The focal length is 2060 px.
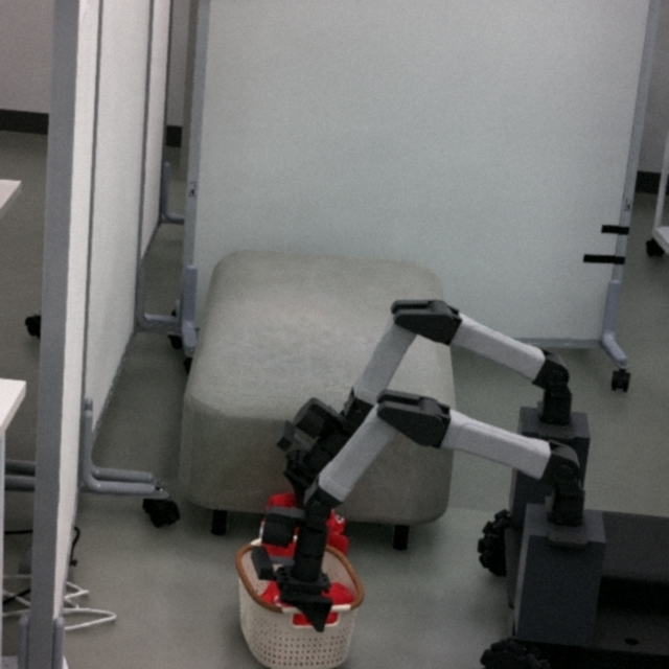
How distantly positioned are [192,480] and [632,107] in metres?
1.796

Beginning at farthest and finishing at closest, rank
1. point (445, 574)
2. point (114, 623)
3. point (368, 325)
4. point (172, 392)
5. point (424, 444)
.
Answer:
point (172, 392)
point (368, 325)
point (445, 574)
point (114, 623)
point (424, 444)

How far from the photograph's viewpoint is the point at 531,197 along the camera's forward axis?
5.555 m

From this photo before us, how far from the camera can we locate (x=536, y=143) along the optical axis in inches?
216.74

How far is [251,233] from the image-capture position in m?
5.475

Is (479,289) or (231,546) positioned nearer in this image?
(231,546)

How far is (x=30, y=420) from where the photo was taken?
503.6 centimetres

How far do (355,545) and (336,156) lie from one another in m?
1.302

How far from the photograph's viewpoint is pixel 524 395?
5482 mm

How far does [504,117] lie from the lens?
5.467m

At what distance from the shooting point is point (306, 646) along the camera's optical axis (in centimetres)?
393.7

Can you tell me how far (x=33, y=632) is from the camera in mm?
3543

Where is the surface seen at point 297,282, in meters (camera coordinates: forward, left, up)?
(4.968, 0.090, 0.125)

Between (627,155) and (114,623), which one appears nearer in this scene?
(114,623)

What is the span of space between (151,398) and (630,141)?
57.80 inches

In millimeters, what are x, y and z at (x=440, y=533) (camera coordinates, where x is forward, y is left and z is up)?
(4623, -238, -447)

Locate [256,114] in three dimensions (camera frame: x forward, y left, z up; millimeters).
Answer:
(5365, 203, 573)

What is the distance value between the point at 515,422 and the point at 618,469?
0.347 m

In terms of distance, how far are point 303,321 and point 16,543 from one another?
2.744ft

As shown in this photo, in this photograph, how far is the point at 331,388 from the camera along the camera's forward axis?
4.418 meters

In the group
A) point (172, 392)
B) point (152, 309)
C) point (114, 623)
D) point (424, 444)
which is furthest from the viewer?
point (152, 309)

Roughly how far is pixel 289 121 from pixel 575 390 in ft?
3.470

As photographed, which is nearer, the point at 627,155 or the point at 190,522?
the point at 190,522
